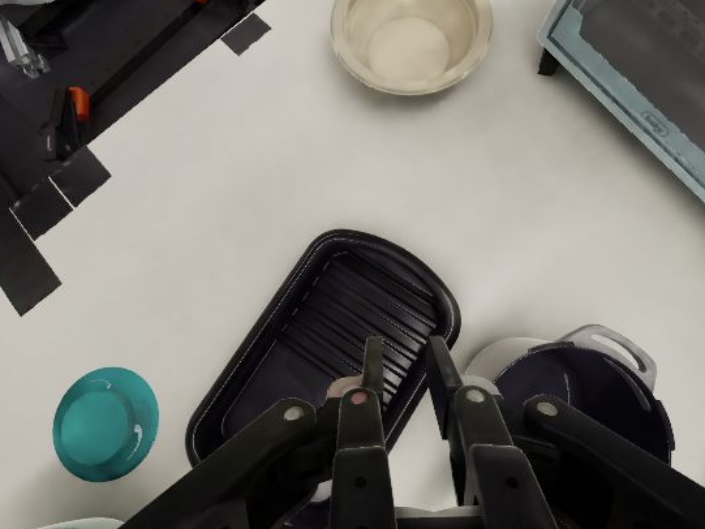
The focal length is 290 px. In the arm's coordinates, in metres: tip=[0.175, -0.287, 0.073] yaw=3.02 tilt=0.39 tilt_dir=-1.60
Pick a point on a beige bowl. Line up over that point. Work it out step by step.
Beige bowl: pixel (411, 17)
Spot straight below the gripper: (396, 330)
Error right in the picture ≈ 0.018 m
Error up in the picture ≈ 0.340 m
Picture right, in the arm's axes = (cos(yaw), sin(yaw)) = (cos(3.02), sin(3.02)) = (-0.993, 0.121)
Picture up, in the arm's axes = (-sin(yaw), cos(yaw)) = (-0.121, -0.993)
Move = error right × picture right + error up × picture up = 0.018 × (-0.993, 0.121) + 0.340 × (-0.121, -0.993) = (-0.059, -0.335) m
New position = tip + move = (0.175, -0.287) + (-0.059, -0.335) = (0.116, -0.622) m
Length of the move = √((-0.059)² + (-0.335)²) = 0.340 m
Lined up to begin with (within 0.02 m)? 0.340 ≥ 0.02, so no
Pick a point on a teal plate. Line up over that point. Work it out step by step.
Teal plate: pixel (102, 438)
Spot straight below the gripper: (396, 330)
Error right in the picture ≈ -0.264 m
Error up in the picture ≈ -0.096 m
Picture right, in the arm's axes = (cos(yaw), sin(yaw)) = (cos(3.02), sin(3.02)) = (-0.993, 0.121)
Picture up, in the arm's axes = (-sin(yaw), cos(yaw)) = (-0.121, -0.993)
Move = error right × picture right + error up × picture up = -0.264 × (-0.993, 0.121) + (-0.096) × (-0.121, -0.993) = (0.274, 0.063) m
New position = tip + move = (0.175, -0.287) + (0.274, 0.063) = (0.449, -0.224) m
Length of the move = √(0.274² + 0.063²) = 0.281 m
Lined up to begin with (within 0.02 m)? 0.281 ≥ 0.02, so no
